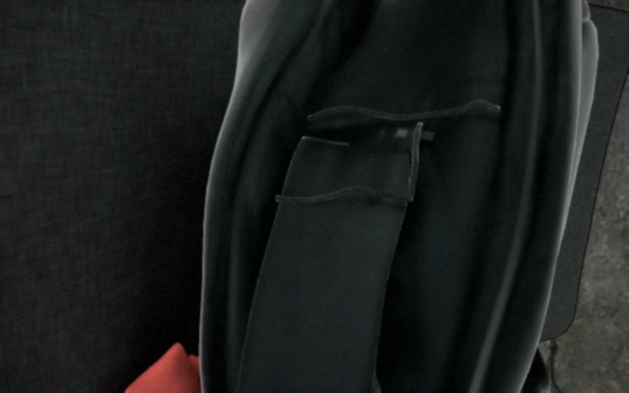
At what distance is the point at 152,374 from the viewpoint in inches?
11.11

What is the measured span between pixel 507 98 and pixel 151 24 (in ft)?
0.746

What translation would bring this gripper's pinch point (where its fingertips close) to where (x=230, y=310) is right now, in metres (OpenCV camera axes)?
(-0.024, -0.012, 0.006)

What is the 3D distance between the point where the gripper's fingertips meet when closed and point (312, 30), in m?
0.096

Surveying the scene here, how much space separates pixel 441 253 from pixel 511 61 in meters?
0.050

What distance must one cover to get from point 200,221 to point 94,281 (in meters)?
0.097

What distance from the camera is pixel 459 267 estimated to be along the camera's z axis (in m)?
0.114

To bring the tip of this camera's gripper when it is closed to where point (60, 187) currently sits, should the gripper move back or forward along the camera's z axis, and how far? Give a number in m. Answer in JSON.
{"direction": "forward", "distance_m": 0.109}

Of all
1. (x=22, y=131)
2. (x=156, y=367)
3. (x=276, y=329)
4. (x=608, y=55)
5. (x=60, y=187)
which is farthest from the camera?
(x=608, y=55)

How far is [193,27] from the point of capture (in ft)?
0.966

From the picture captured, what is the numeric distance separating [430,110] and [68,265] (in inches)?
9.01

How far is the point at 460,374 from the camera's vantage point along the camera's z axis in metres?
0.123

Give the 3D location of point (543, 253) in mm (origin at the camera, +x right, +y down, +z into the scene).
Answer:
(60, 15, 114)

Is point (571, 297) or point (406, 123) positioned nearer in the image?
point (406, 123)

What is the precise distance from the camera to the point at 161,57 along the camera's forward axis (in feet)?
0.906

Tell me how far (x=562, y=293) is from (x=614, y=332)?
664 millimetres

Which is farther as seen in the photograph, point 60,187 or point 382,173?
point 60,187

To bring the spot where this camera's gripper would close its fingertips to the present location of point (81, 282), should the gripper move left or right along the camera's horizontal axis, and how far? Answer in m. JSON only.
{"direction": "left", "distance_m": 0.137}

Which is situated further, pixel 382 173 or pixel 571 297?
pixel 571 297

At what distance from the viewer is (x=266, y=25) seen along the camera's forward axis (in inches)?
5.13

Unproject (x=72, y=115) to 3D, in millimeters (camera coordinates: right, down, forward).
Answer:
(-127, -43, 230)

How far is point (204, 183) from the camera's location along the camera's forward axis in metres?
0.344

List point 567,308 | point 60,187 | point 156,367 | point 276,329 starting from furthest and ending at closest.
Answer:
point 567,308 → point 156,367 → point 60,187 → point 276,329

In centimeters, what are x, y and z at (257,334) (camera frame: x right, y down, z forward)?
(-1.3, 3.2, 10.1)

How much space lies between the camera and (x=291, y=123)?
128 millimetres

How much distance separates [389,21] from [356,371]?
0.325 ft

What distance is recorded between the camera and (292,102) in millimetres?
126
